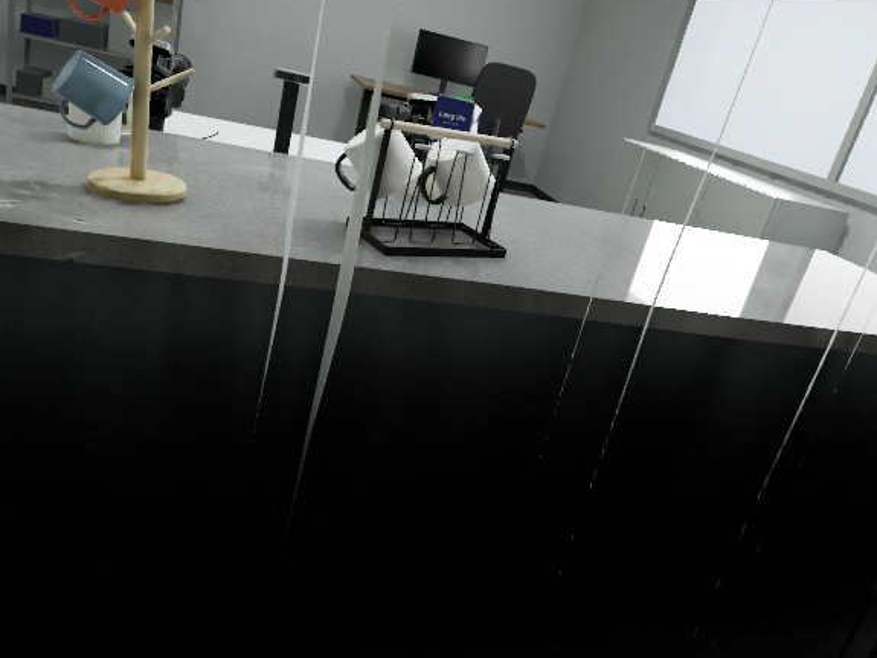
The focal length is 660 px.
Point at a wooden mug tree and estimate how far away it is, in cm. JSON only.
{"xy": [124, 180], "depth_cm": 91.0}
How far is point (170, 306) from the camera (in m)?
0.819
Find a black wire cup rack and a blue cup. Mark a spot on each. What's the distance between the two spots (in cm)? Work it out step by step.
Black wire cup rack: pixel (391, 124), depth ~ 91.2 cm
Blue cup: pixel (96, 96), depth ~ 83.2 cm
Difference in the image plane ~ 36.3 cm
Depth difference = 91.2 - 83.2 = 8.0 cm
Straight-line distance = sqrt(difference in the image plane**2 + depth difference**2) = sqrt(36.3**2 + 8.0**2) = 37.2 cm
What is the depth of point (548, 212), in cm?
148.0
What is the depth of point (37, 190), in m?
0.840
